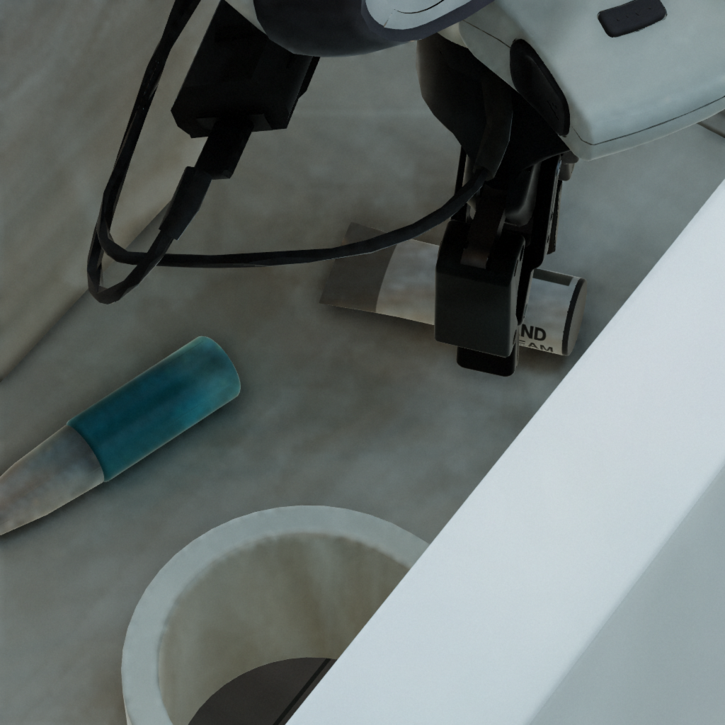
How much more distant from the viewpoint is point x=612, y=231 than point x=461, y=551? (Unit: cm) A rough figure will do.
Estimated 39 centimetres.
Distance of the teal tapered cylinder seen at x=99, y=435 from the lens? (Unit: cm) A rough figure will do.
I'd estimate 107 centimetres.
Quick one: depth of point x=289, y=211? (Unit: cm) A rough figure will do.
116 centimetres or so.
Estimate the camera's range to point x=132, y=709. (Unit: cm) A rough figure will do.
Close to 96 centimetres.
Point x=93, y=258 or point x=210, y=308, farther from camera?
Point x=210, y=308.
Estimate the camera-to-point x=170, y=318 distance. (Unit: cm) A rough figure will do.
Looks like 113 centimetres.
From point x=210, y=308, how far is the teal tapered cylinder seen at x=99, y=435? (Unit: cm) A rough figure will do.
It's about 9 centimetres.
